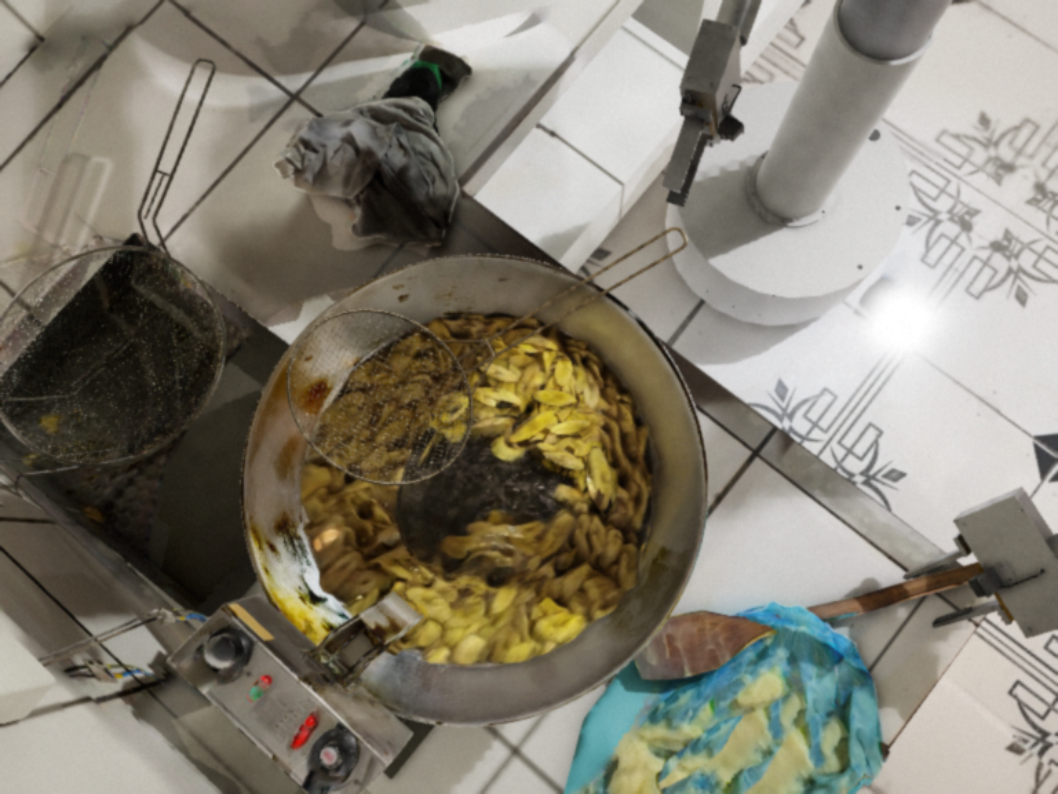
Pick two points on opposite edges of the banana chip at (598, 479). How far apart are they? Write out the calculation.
True span ≈ 8.6 cm
Edge pixels: (593, 445), (603, 511)
Apparent span = sqrt((603 - 593)^2 + (511 - 445)^2) = 67 px
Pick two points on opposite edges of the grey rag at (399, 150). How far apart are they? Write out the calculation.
True span ≈ 19.6 cm
Edge pixels: (355, 205), (433, 111)
Apparent span = sqrt((433 - 355)^2 + (205 - 111)^2) = 122 px
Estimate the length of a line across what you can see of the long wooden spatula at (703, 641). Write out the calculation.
True span ≈ 8.3 cm
Edge pixels: (696, 610), (711, 671)
Apparent span = sqrt((711 - 696)^2 + (671 - 610)^2) = 63 px
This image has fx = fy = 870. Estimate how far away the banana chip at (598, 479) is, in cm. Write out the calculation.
Distance from the camera = focal length * true span / apparent span = 870 * 8.6 / 67 = 111.7 cm
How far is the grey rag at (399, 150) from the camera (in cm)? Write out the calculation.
Distance from the camera = focal length * true span / apparent span = 870 * 19.6 / 122 = 139.8 cm
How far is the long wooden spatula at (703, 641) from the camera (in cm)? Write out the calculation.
Distance from the camera = focal length * true span / apparent span = 870 * 8.3 / 63 = 114.6 cm
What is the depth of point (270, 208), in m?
1.414
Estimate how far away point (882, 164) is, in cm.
191.5
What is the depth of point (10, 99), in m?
1.482
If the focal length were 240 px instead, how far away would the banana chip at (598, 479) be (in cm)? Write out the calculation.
Distance from the camera = focal length * true span / apparent span = 240 * 8.6 / 67 = 30.8 cm
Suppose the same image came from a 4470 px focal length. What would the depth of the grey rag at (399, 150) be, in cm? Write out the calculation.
Distance from the camera = focal length * true span / apparent span = 4470 * 19.6 / 122 = 718.1 cm
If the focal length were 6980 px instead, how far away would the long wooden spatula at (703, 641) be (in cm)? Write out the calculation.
Distance from the camera = focal length * true span / apparent span = 6980 * 8.3 / 63 = 919.6 cm
